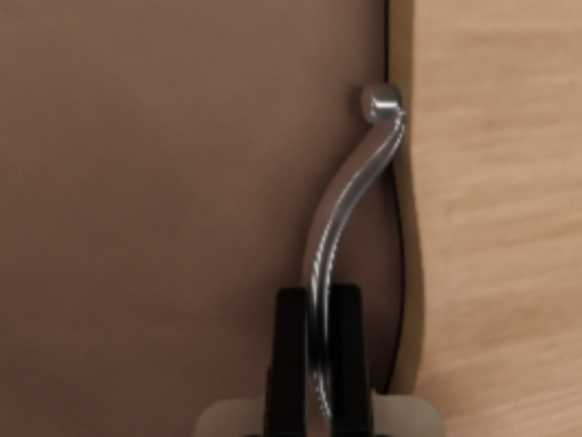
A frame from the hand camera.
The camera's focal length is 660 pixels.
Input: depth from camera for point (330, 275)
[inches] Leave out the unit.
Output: 5.0
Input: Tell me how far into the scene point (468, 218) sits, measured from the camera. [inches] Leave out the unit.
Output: 4.8
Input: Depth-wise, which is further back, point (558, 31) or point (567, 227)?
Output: point (567, 227)
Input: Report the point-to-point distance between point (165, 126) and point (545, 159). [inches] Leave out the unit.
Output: 2.8
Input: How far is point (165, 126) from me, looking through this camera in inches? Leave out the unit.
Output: 4.7
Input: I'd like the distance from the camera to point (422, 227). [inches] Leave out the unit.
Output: 4.8
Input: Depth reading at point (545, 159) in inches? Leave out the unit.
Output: 4.6
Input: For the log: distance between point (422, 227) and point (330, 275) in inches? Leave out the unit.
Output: 0.8
